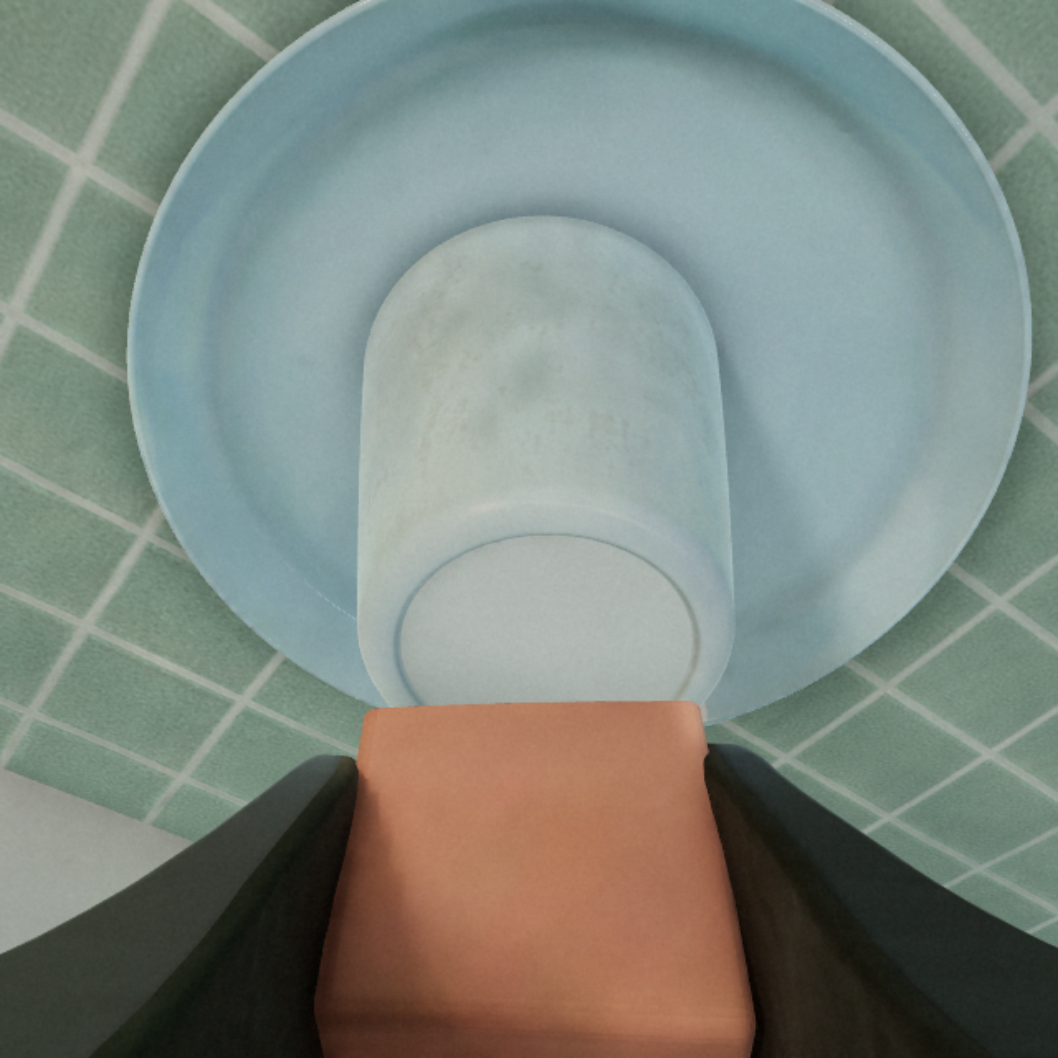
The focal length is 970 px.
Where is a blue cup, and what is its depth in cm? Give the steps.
Pixel: (523, 379)
Endpoints: (360, 462), (726, 462)
Size in pixels = 726 - 360 = 366 px
Actual size: about 6.0 cm
Depth = focal length * actual size / size in pixels = 970 * 6.0 / 366 = 15.9 cm
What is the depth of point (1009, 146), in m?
0.185
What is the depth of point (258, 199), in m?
0.184
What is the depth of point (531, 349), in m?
0.152
